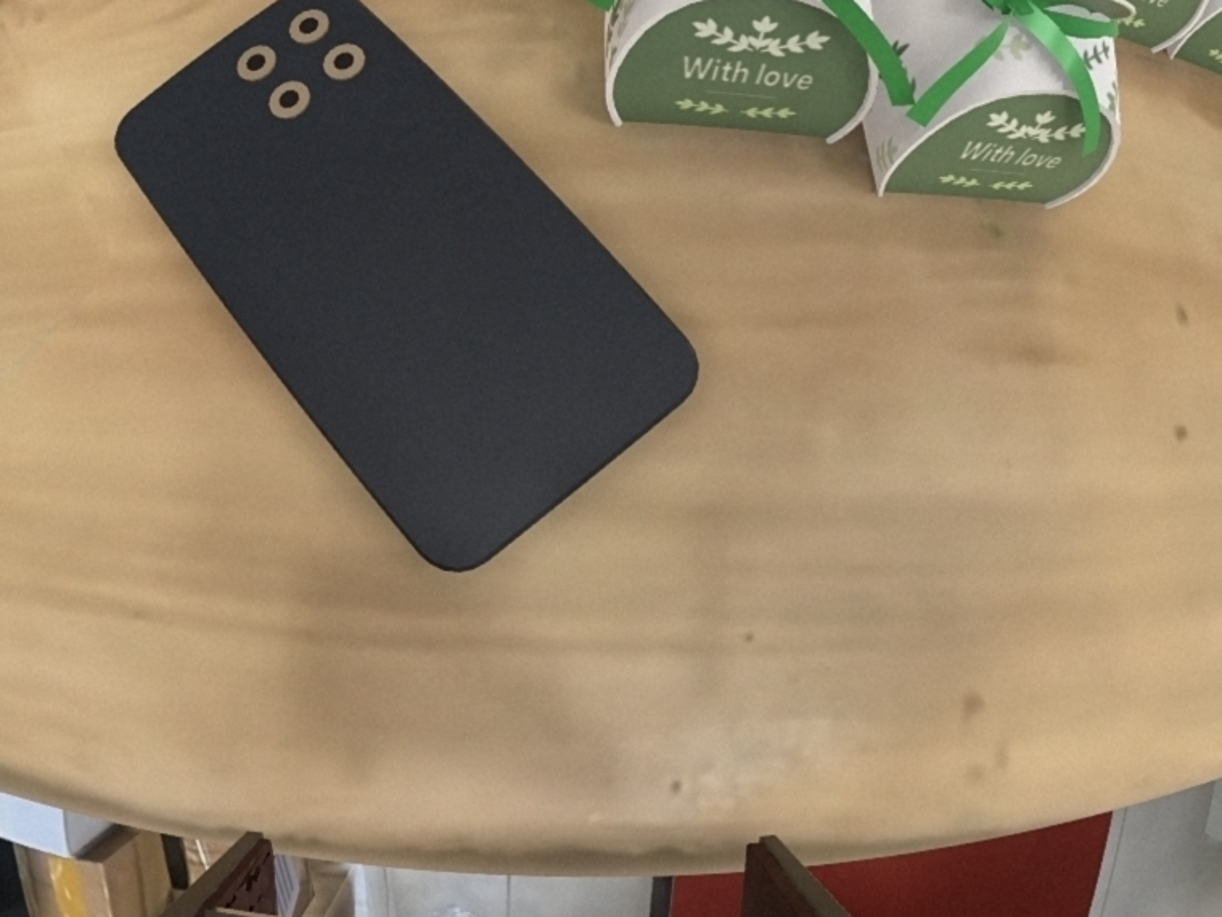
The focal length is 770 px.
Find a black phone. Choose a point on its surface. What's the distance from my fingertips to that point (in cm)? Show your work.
Where the fingertips would meet: pixel (509, 894), depth ≈ 13.3 cm
Black phone: pixel (484, 314), depth ≈ 19.4 cm
Forward = object depth - fingertip depth = 19.4 - 13.3 = 6.1 cm
Right of the fingertips ≈ -0.7 cm
Down from the fingertips ≈ -12.1 cm
Straight-line distance = sqrt(forward^2 + right^2 + down^2) = sqrt(6.1^2 + (-0.7)^2 + (-12.1)^2) = 13.6 cm
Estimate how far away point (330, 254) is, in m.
0.197
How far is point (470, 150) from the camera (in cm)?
19.9
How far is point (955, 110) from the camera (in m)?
0.159
